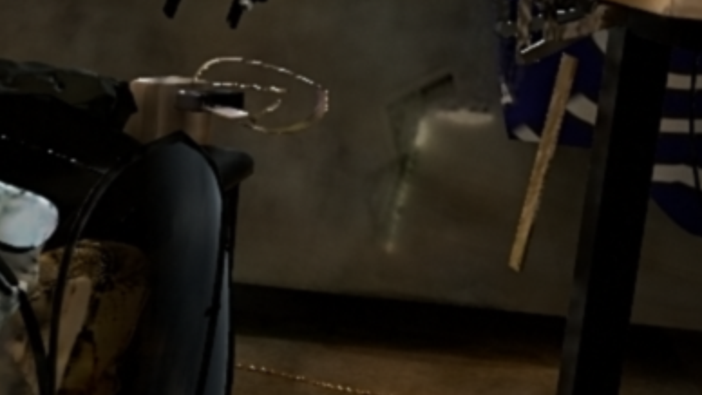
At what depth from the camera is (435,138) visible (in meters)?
2.309

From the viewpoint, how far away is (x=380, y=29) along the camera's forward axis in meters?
2.240

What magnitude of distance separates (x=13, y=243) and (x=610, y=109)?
709 mm

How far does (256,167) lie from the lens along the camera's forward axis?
91.91 inches

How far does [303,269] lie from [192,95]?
82.2 cm

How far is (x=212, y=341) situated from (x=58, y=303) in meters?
0.209

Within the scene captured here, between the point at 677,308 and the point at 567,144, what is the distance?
0.421 metres

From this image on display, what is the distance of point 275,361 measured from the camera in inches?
93.72

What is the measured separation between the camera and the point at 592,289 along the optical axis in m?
1.392

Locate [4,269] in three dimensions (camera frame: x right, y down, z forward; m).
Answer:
(-0.219, 0.045, 0.845)

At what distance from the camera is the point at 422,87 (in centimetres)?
227.6

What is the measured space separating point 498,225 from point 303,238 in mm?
347

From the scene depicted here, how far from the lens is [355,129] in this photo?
90.77 inches

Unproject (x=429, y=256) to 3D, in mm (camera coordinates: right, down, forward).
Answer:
(141, 105, 2391)

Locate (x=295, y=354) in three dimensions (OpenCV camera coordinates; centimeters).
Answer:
(-10.0, 28.5, 243.3)

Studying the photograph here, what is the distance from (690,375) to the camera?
8.404ft

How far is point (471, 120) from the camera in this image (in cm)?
229.6
